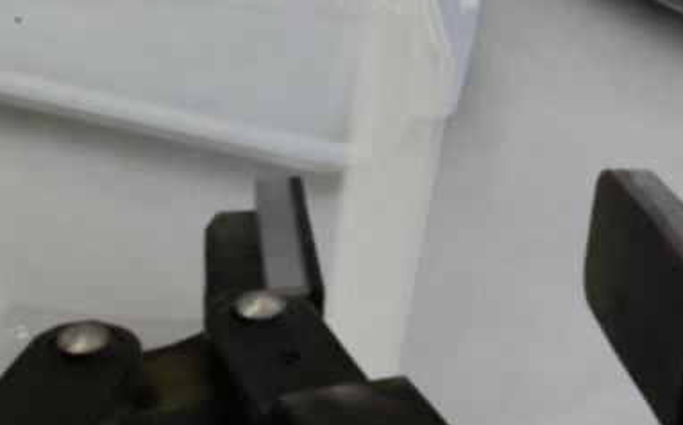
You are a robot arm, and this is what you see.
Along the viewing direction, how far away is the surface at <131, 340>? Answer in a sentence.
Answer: The depth of the surface at <131, 340> is 11.7 cm.
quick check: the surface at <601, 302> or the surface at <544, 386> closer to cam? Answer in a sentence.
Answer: Comparing the surface at <601, 302> and the surface at <544, 386>, the smaller distance from the camera belongs to the surface at <601, 302>.
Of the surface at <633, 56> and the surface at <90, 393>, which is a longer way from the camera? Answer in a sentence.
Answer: Of the two, the surface at <633, 56> and the surface at <90, 393>, the farther is the surface at <633, 56>.
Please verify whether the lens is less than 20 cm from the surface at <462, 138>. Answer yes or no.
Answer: No
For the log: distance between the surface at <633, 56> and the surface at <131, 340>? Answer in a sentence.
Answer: The surface at <131, 340> lies at a distance from the surface at <633, 56> of about 26.4 cm.
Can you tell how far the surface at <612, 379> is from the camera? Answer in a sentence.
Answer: Along the camera's viewing axis, the surface at <612, 379> is 28.0 cm out.
